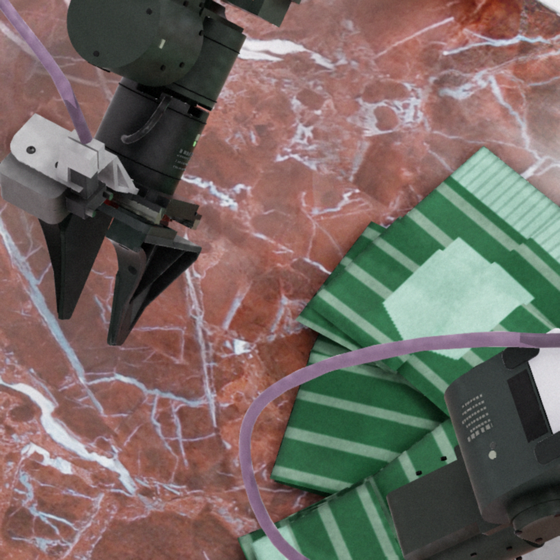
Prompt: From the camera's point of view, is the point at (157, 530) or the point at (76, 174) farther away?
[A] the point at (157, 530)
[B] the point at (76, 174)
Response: A

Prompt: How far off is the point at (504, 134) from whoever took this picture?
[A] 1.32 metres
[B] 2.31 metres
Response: A

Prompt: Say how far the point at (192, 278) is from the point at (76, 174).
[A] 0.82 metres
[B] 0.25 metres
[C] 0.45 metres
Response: B

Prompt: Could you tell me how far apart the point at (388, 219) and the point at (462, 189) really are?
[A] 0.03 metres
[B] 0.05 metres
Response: B

